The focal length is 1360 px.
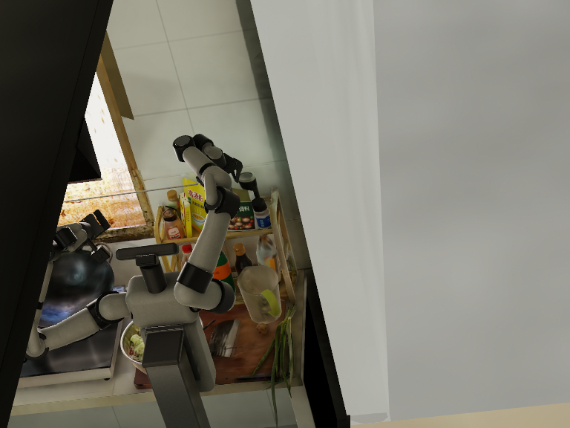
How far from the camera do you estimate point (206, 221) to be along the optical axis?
150.21 inches

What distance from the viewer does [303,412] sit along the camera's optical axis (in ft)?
14.896

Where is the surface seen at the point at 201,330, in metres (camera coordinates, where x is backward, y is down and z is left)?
(-4.032, 0.345, 0.248)

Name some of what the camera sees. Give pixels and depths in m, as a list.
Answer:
- green onions (282, 380): 4.309 m
- cleaver (226, 334): 4.493 m
- wooden spice rack (285, 286): 4.646 m
- frosted jug (255, 283): 4.530 m

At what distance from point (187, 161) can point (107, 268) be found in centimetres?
73.3

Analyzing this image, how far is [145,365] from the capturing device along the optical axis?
151.85 inches

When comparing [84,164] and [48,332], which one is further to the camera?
[84,164]

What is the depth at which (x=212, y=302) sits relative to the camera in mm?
3865

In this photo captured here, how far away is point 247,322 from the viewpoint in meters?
4.523

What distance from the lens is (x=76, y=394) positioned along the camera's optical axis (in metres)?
4.450

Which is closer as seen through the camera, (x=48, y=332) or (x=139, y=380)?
(x=48, y=332)

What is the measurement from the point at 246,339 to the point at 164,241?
0.420m

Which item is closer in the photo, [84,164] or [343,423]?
[84,164]

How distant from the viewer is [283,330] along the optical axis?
4465 mm

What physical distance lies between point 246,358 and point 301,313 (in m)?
0.273

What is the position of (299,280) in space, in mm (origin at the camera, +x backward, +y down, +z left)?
(-4675, 228, -50)

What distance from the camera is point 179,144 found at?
4014 mm

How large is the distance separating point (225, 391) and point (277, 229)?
1.793 ft
